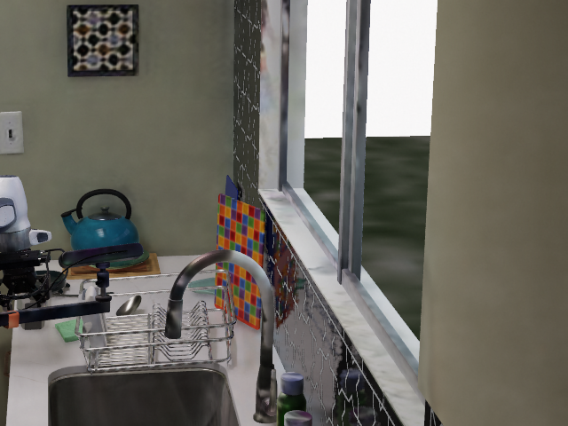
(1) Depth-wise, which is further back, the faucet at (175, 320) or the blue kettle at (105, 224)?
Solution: The blue kettle.
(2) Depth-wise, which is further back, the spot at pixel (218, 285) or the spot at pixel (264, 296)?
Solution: The spot at pixel (218, 285).
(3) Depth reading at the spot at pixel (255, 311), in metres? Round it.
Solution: 3.5 m.
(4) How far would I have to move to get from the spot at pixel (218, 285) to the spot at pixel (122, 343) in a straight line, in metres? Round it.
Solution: 0.4 m.
